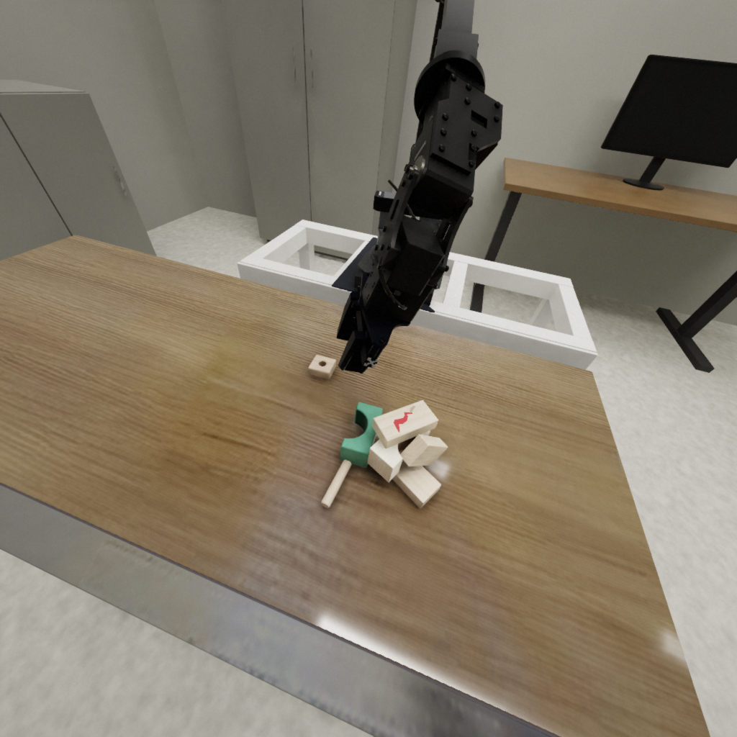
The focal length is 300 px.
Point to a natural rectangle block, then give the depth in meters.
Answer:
(419, 414), 0.290 meters

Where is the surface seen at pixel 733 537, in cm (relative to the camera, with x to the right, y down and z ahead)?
(128.1, 59.2, 105.1)

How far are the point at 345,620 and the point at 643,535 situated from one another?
286 millimetres

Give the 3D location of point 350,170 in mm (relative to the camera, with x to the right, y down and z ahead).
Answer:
(-112, -1207, 1823)

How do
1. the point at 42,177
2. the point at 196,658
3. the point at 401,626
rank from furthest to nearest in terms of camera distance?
the point at 42,177 → the point at 196,658 → the point at 401,626

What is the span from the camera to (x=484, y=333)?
0.50m

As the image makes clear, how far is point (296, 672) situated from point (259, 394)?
0.25 metres

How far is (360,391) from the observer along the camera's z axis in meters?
0.38

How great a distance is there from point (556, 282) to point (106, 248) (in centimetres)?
90.4

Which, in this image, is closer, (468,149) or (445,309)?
(468,149)

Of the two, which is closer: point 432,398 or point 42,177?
point 432,398

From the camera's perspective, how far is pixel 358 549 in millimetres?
254

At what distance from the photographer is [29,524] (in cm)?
24.1

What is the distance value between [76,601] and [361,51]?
2.38 m

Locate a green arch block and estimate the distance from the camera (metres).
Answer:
[353, 448], 0.289 metres

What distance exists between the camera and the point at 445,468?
315 millimetres

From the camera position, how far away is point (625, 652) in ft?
0.73

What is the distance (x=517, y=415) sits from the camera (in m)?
0.38

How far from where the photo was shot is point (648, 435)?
52.89 inches
